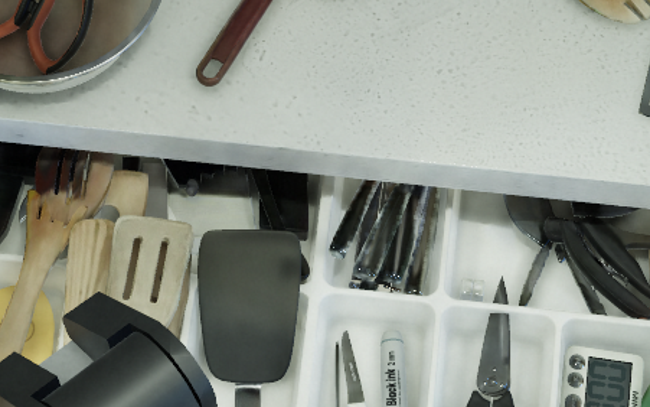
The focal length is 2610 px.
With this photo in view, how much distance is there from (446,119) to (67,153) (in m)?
0.297

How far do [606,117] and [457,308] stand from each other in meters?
0.186

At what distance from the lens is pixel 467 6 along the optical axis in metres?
1.981

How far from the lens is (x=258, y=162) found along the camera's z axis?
1947 mm

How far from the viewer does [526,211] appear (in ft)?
6.702

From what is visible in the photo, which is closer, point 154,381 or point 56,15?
point 154,381

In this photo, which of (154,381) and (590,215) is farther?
(590,215)

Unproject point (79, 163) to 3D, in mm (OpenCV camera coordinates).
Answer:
(-188, -30, 2001)

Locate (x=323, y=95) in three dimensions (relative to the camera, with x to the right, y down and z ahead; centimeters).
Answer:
(-0.1, -8.0, 194.3)

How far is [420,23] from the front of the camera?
6.475 ft

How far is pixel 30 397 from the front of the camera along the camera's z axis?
1442 mm

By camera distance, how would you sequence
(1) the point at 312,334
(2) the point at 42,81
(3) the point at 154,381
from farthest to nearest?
(1) the point at 312,334 → (2) the point at 42,81 → (3) the point at 154,381

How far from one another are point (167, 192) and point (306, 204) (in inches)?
4.41

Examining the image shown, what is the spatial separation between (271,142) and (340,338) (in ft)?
0.609

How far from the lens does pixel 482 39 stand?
6.458ft

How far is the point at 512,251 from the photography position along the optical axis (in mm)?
2059

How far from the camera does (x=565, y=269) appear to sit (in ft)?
6.735
